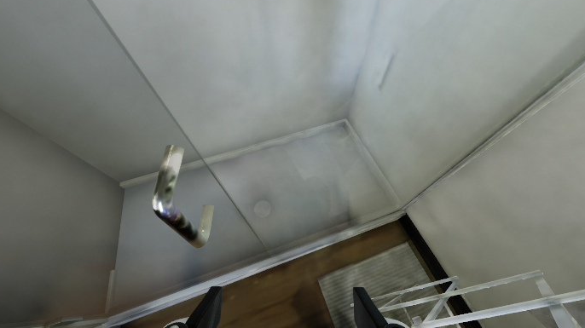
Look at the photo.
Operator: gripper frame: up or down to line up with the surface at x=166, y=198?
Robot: Up
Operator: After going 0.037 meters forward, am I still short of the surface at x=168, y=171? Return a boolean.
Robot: True
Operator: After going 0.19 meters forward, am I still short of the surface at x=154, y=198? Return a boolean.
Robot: False
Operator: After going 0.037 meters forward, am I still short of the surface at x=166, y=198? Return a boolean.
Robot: True
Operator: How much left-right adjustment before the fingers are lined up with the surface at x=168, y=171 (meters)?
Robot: Left: 0.140 meters
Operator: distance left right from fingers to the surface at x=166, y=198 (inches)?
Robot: Left: 5.4 inches
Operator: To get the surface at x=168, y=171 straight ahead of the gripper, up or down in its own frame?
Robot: Up
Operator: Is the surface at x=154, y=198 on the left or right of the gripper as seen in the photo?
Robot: Left
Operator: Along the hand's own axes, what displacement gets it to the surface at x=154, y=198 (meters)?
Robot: Left: 0.149 meters, up: 0.055 meters and forward: 0.081 meters
